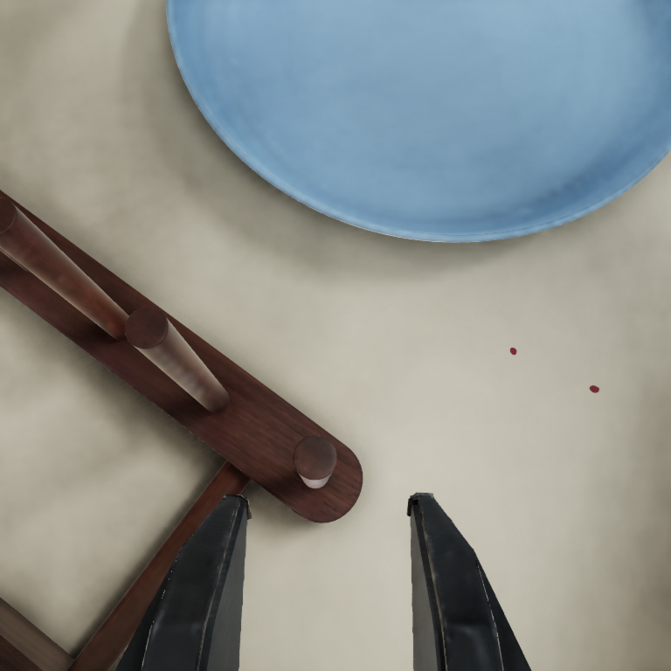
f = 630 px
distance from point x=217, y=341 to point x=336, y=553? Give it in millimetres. 80 millimetres
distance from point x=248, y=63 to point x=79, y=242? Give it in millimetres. 91 millimetres
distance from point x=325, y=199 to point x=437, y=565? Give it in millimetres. 152 millimetres
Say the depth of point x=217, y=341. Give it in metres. 0.216 metres
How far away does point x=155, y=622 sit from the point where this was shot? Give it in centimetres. 7.7 centimetres
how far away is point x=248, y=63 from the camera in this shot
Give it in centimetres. 23.7 centimetres
